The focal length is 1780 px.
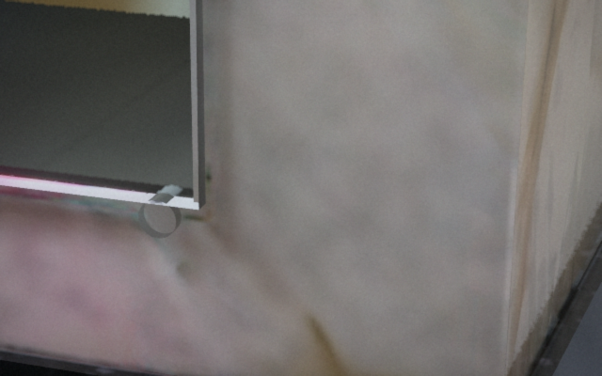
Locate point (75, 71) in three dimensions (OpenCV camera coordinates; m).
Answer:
(-0.100, -0.052, 0.787)

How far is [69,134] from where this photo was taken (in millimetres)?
799

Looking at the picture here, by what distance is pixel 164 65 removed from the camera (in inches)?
30.41

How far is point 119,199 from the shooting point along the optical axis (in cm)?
78.9

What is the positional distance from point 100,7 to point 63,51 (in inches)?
1.11

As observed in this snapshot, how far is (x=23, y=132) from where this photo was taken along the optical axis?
80.7 centimetres

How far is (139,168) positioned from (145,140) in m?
0.014

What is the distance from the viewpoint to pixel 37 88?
0.797 meters

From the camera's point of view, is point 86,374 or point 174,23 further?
point 86,374

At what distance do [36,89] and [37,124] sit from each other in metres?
0.017

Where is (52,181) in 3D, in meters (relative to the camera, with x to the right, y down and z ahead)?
(-0.113, -0.003, 0.810)

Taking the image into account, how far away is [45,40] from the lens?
787mm

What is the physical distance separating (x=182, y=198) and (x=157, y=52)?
0.221 feet

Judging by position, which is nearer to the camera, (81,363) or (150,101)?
(150,101)

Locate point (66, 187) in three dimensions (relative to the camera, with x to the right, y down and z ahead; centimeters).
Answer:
(-10.6, 0.0, 80.3)

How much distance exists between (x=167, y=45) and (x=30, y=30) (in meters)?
0.066

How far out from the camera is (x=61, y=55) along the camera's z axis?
30.98 inches

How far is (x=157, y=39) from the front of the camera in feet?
2.523

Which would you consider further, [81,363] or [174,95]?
[81,363]

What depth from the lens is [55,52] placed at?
2.583ft
